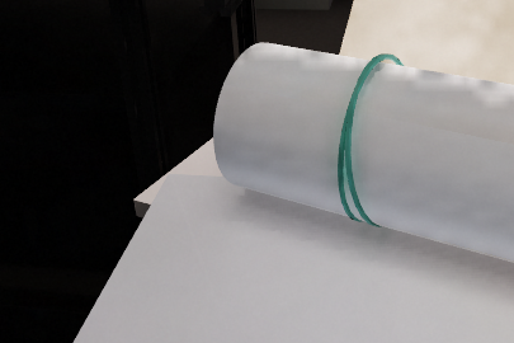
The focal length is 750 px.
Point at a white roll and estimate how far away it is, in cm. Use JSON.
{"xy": [463, 136], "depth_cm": 26.6}
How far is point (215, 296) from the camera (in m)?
0.283
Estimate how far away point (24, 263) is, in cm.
111.5
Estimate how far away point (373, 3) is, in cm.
57.7
